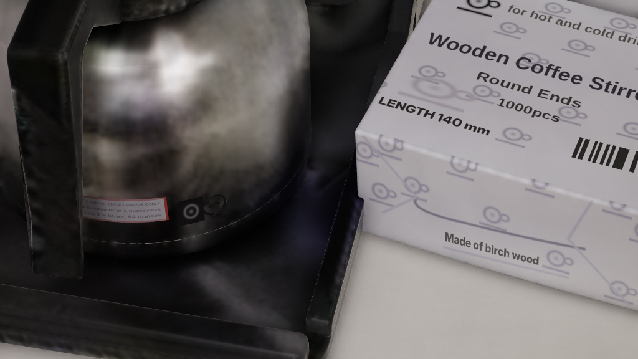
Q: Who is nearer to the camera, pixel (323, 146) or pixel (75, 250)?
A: pixel (75, 250)
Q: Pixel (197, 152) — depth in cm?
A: 56.4cm
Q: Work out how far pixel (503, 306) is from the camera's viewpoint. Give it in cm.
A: 60.2cm
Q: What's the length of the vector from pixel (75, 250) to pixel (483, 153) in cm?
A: 19.0cm
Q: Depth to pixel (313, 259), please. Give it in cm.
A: 61.0cm
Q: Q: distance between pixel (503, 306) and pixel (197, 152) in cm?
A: 16.4cm
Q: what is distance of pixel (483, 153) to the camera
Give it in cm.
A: 58.5cm
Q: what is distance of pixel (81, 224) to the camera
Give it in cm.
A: 52.8cm
